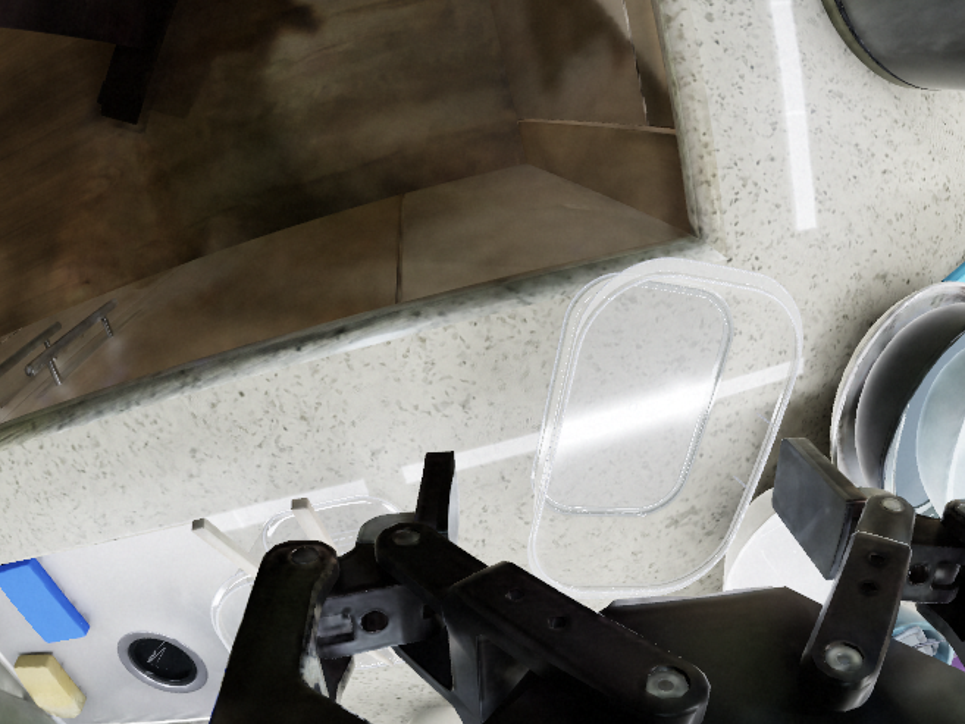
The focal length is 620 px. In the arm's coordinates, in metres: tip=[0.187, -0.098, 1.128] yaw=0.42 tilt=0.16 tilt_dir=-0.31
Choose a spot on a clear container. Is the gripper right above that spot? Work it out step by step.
Clear container: pixel (666, 498)
Where the gripper would land: (438, 161)
Offset right in the image ≈ 0.100 m
Offset up in the image ≈ -0.148 m
Image right, in the arm's axes = (cos(yaw), sin(yaw)) = (cos(0.42), sin(0.42)) = (0.913, 0.408)
Image up, in the arm's axes = (-sin(yaw), cos(yaw)) = (-0.408, 0.913)
Move = offset right × image right + offset up × image up = 0.100 × (0.913, 0.408) + (-0.148) × (-0.408, 0.913) = (0.152, -0.094) m
Target = tip + move = (0.187, -0.098) + (0.152, -0.094) = (0.339, -0.192) m
Length of the move = √(0.152² + (-0.094)²) = 0.179 m
Lined up (within 0.02 m)? 0.179 ≥ 0.02, so no
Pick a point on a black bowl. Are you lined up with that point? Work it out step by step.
Black bowl: pixel (912, 344)
Where the gripper would land: (438, 161)
Offset right in the image ≈ 0.238 m
Offset up in the image ≈ -0.028 m
Image right, in the arm's axes = (cos(yaw), sin(yaw)) = (cos(0.42), sin(0.42)) = (0.913, 0.408)
Image up, in the arm's axes = (-sin(yaw), cos(yaw)) = (-0.408, 0.913)
Move = offset right × image right + offset up × image up = 0.238 × (0.913, 0.408) + (-0.028) × (-0.408, 0.913) = (0.229, 0.072) m
Target = tip + move = (0.187, -0.098) + (0.229, 0.072) = (0.416, -0.026) m
Length of the move = √(0.229² + 0.072²) = 0.240 m
Lined up (within 0.02 m)? 0.240 ≥ 0.02, so no
